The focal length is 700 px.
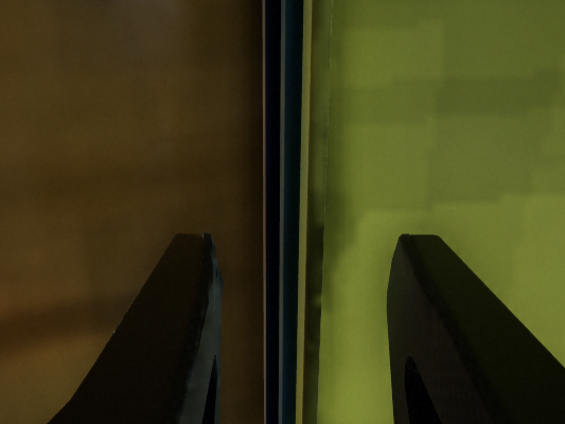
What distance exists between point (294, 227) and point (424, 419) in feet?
0.101

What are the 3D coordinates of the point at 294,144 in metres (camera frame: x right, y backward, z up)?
(0.002, -0.091, 0.009)

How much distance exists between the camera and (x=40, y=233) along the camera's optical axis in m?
0.108

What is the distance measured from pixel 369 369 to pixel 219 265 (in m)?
0.031

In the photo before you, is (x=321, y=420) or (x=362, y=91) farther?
(x=321, y=420)

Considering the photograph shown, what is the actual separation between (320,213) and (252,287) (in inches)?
1.71

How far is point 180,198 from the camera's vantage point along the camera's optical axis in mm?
114

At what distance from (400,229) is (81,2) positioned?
5.7cm

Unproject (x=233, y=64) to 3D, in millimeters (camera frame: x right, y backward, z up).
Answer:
(-8, -108, 23)

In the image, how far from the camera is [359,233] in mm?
105

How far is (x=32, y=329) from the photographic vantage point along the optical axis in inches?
4.48

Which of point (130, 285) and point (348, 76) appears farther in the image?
point (130, 285)

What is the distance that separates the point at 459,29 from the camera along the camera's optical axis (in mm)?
97

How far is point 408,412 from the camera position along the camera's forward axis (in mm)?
80

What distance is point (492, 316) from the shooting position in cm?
6.7

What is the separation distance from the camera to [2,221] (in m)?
0.105

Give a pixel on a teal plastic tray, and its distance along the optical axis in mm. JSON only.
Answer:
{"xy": [286, 113], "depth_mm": 89}
